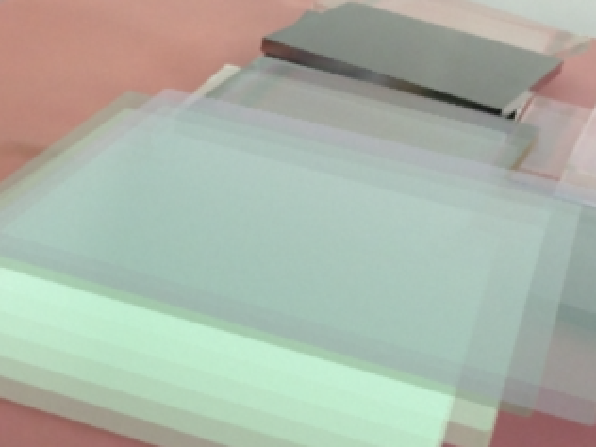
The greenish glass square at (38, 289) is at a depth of 16.9 cm.
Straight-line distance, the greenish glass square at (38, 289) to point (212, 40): 18.6 cm.
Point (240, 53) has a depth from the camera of 34.1 cm.
